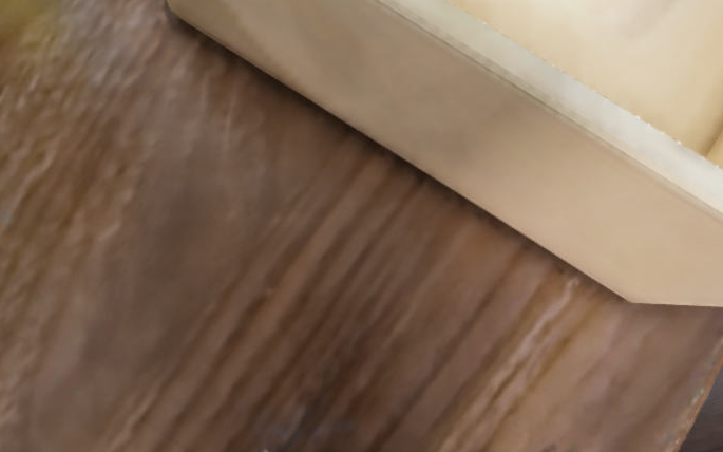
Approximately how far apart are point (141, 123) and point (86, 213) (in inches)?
1.02

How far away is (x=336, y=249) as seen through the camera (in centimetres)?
14.4

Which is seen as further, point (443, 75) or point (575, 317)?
point (575, 317)

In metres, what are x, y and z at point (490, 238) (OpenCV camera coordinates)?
(0.031, 0.003, 0.149)

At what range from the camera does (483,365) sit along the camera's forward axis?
0.476 feet

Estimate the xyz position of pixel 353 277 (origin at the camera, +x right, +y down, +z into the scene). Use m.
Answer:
(-0.002, 0.012, 0.144)

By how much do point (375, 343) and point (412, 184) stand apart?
0.04 metres

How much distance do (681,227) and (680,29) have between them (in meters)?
0.08

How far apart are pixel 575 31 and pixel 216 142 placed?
0.295ft

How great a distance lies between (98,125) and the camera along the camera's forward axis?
14.0 centimetres

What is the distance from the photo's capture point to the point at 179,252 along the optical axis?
13.9 cm

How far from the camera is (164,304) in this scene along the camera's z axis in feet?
0.45

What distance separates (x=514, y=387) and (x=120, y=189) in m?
0.10

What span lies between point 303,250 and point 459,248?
3.8 centimetres

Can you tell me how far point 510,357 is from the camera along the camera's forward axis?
14.6 centimetres

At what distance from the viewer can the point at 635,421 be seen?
0.15 m

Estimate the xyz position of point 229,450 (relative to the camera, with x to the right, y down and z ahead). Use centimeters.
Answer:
(-3.1, 5.2, 13.6)

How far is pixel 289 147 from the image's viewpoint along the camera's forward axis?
14.5 cm

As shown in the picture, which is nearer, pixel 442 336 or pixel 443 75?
pixel 443 75

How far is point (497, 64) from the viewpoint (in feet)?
0.28
